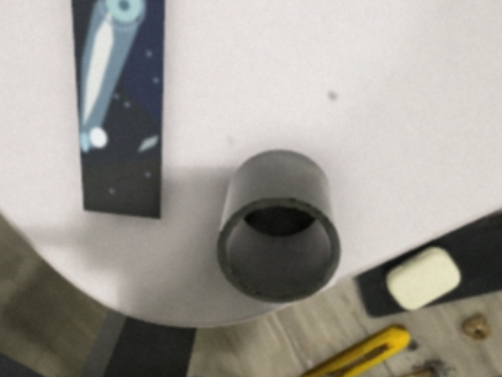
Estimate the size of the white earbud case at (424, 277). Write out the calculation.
Physical span ≈ 5.9 cm
Edge pixels: (392, 296), (452, 261)
Span in the image = √((452 − 392)² + (296 − 261)²) = 69 px
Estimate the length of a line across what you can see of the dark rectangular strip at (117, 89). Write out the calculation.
Physical span ≈ 2.5 cm
Edge pixels: (76, 89), (163, 90)
Span in the image = √((163 − 76)² + (90 − 89)²) = 87 px
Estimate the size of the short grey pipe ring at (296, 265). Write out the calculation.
Physical span ≈ 4.7 cm
Edge pixels: (279, 149), (279, 303)
Span in the image = 303 − 149 = 154 px
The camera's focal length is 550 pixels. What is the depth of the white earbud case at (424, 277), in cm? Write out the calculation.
Distance from the camera = focal length × physical span ÷ span in the image = 550 × 5.9 ÷ 69 = 47.0 cm
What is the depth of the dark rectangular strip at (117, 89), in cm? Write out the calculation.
Distance from the camera = focal length × physical span ÷ span in the image = 550 × 2.5 ÷ 87 = 15.8 cm
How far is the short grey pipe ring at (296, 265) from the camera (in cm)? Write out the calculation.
Distance from the camera = focal length × physical span ÷ span in the image = 550 × 4.7 ÷ 154 = 16.8 cm
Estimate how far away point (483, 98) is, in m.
0.163
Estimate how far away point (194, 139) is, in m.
0.168
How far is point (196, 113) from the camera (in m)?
0.164
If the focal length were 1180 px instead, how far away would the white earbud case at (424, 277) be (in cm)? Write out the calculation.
Distance from the camera = focal length × physical span ÷ span in the image = 1180 × 5.9 ÷ 69 = 100.9 cm
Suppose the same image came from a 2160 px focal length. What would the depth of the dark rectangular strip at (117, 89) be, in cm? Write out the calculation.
Distance from the camera = focal length × physical span ÷ span in the image = 2160 × 2.5 ÷ 87 = 62.1 cm
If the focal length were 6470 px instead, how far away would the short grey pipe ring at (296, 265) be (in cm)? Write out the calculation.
Distance from the camera = focal length × physical span ÷ span in the image = 6470 × 4.7 ÷ 154 = 197.5 cm
